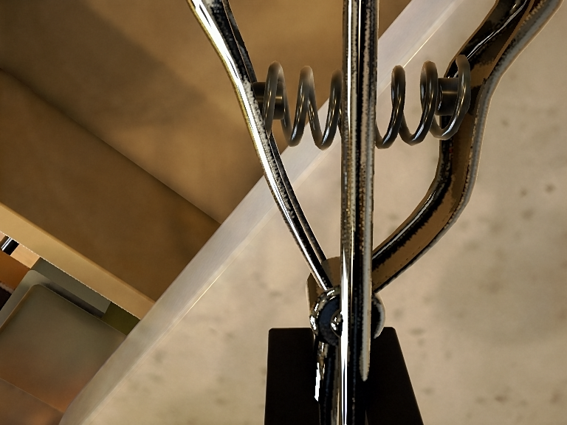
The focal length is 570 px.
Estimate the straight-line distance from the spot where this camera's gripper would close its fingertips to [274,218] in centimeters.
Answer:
6.2

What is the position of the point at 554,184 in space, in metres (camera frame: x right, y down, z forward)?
(0.070, -0.007, 0.148)

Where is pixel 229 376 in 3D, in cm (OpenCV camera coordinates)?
(-1.6, 5.0, 17.4)

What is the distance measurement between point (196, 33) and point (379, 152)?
197 mm

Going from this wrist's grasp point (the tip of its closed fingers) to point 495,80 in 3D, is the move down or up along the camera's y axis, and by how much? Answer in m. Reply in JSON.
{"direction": "up", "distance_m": 0.043}

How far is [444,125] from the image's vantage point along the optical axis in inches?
3.16

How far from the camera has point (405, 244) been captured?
0.08 meters

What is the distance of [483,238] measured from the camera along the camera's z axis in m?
0.15

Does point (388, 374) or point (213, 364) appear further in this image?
point (213, 364)

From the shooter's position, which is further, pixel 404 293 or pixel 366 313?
pixel 404 293

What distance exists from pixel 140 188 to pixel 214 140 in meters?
0.05

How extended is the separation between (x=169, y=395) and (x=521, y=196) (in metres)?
0.12

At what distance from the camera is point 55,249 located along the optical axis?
240 mm

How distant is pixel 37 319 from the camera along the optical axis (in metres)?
0.26

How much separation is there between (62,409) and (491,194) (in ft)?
0.60

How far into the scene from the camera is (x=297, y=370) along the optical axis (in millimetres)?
82

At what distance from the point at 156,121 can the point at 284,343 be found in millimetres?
263

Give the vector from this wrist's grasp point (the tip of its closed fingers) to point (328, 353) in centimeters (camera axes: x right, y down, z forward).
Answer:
(-0.2, -0.9, -2.2)

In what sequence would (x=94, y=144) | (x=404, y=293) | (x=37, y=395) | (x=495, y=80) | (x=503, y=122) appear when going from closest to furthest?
(x=495, y=80) → (x=503, y=122) → (x=404, y=293) → (x=37, y=395) → (x=94, y=144)

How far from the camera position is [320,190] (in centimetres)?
14.9

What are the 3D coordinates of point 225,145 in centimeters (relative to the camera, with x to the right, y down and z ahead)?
(-3.4, -3.9, 33.6)

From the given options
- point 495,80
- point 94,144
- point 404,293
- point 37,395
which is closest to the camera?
point 495,80

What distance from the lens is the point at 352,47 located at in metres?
0.06

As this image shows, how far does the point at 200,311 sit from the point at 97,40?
206 mm

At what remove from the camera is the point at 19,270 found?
33.7cm

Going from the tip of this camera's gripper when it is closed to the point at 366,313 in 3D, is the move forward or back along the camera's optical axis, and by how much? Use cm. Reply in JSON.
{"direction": "back", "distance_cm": 2.5}

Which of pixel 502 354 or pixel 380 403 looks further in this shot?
pixel 502 354
